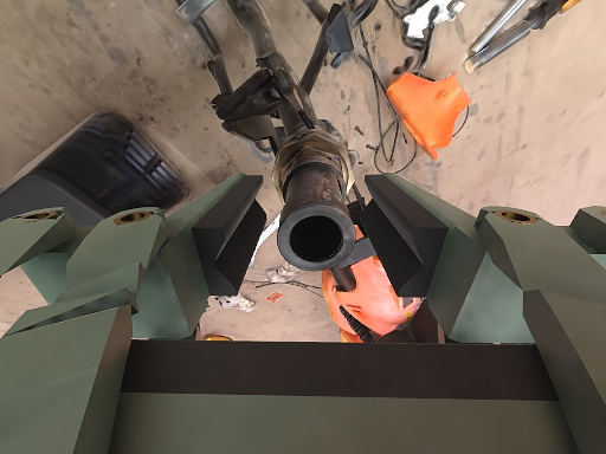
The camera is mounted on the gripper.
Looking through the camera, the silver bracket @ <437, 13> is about 51 centimetres away.
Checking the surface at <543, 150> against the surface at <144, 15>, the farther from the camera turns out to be the surface at <543, 150>.
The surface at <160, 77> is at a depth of 50 centimetres.
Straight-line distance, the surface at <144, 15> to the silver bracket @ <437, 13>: 64 centimetres.
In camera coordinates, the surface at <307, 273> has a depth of 101 centimetres.
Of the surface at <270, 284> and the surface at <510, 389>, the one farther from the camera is the surface at <270, 284>.
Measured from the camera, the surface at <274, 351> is 2 centimetres away.
